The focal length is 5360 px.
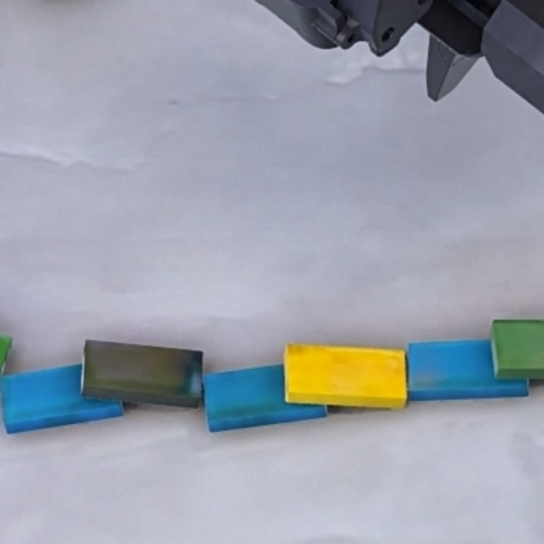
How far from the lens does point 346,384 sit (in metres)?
1.964

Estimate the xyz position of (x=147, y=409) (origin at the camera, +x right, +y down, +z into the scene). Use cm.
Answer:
(-4.6, 5.1, 198.6)

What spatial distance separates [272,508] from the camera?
1956 millimetres

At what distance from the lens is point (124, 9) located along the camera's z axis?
2.086m

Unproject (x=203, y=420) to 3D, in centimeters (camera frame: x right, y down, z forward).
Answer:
(-2.5, 5.5, 198.0)

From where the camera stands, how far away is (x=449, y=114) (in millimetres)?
2040

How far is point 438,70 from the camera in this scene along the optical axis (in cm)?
192.7

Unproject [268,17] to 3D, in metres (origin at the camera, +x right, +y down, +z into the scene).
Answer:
(-0.001, -0.099, 2.076)

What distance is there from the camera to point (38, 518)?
6.451 feet

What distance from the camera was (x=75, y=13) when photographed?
6.851ft

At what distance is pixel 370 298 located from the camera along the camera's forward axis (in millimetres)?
2000

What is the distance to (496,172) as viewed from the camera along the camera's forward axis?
202.3cm
